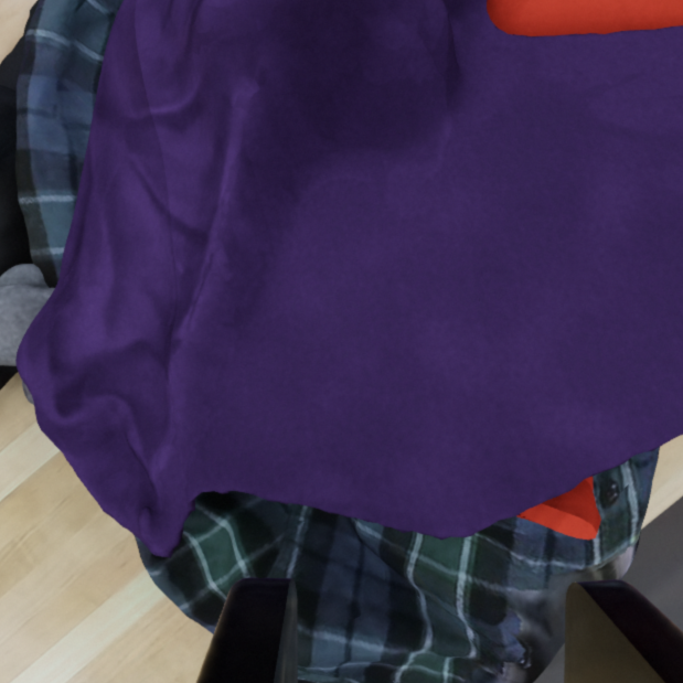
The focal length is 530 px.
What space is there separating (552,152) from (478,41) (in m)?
0.06

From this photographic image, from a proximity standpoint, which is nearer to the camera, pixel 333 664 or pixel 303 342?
pixel 303 342

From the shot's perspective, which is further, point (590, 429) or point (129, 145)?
point (129, 145)

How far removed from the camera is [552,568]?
9.94 inches

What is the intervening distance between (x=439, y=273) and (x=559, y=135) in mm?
72

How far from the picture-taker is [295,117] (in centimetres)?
18.2

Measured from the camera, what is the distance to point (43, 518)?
379 mm

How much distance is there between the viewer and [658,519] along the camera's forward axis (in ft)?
4.90

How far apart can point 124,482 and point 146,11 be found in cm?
17.5

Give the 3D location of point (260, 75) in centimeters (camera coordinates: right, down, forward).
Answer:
(-2.6, -8.5, 16.8)

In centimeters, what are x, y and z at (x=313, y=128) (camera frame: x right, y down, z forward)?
(-1.0, -7.6, 18.8)

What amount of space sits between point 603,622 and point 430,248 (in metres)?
0.14

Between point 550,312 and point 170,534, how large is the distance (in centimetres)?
14.6

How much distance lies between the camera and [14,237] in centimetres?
29.9

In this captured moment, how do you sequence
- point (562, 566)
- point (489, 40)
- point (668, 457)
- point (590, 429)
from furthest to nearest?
point (668, 457), point (562, 566), point (489, 40), point (590, 429)

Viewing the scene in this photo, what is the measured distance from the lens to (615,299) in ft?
0.56

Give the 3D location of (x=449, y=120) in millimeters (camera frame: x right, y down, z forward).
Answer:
(39, -80, 191)

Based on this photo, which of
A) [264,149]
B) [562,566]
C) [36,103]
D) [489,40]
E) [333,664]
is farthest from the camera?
[333,664]

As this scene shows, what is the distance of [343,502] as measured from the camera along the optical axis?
162 millimetres

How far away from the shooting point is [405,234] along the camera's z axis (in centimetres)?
18.3

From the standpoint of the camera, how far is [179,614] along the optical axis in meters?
0.39

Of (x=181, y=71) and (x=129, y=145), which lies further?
(x=129, y=145)

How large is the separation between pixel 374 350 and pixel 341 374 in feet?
0.04
